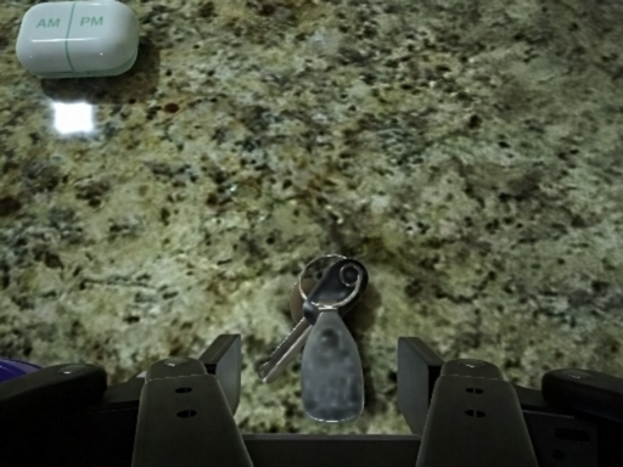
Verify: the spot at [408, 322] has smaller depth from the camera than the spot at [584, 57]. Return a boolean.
True
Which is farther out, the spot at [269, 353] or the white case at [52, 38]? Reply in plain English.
The white case at [52, 38], by depth.
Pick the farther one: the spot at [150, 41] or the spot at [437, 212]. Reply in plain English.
The spot at [150, 41].
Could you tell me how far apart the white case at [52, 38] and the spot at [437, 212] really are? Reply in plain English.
That's roughly 21.0 cm.
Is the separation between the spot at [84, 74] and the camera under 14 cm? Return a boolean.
False
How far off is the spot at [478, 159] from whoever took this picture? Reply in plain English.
It's roughly 21.7 cm from the lens.
